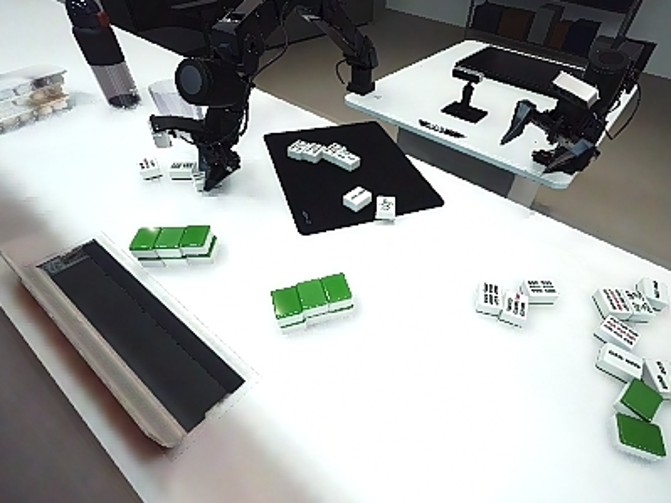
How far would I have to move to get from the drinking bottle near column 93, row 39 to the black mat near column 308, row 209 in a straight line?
My estimate is 629mm.
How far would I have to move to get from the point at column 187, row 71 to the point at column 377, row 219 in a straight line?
My estimate is 358mm.
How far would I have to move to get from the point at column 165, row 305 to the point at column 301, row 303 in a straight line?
My estimate is 199mm.
